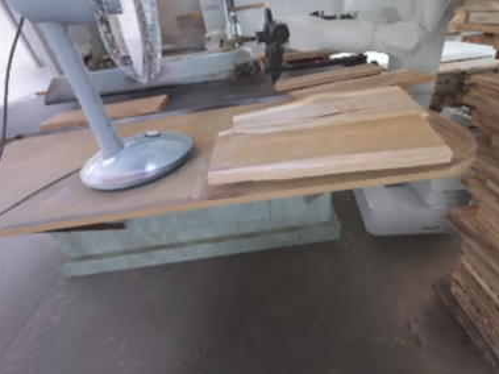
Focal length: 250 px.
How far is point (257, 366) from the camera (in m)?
1.000
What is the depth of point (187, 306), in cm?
125.0
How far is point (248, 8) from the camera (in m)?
1.345
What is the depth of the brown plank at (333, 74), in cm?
108.9
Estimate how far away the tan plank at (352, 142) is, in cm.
52.1
